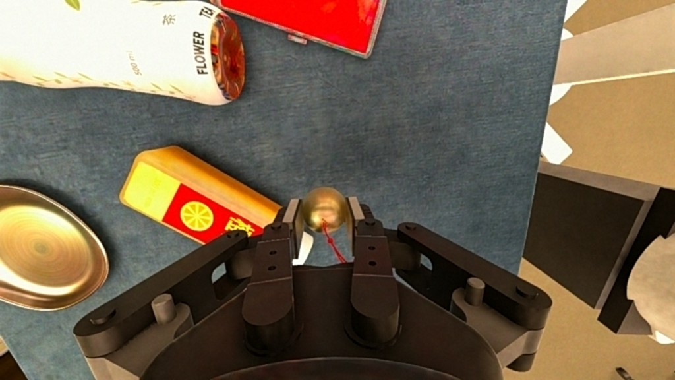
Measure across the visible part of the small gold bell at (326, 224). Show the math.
Real span ≈ 2.2 cm
Endpoints: (307, 225), (342, 224)
Apparent span = √((342 - 307)² + (225 - 224)²) = 35 px
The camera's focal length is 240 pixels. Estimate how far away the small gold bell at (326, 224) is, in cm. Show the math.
Distance from the camera = focal length × real span / apparent span = 240 × 2.2 / 35 = 15.1 cm
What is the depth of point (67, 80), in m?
0.160
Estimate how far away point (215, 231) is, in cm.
18.9
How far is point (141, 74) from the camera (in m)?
0.151
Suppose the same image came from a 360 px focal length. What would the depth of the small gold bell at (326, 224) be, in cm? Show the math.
Distance from the camera = focal length × real span / apparent span = 360 × 2.2 / 35 = 22.6 cm
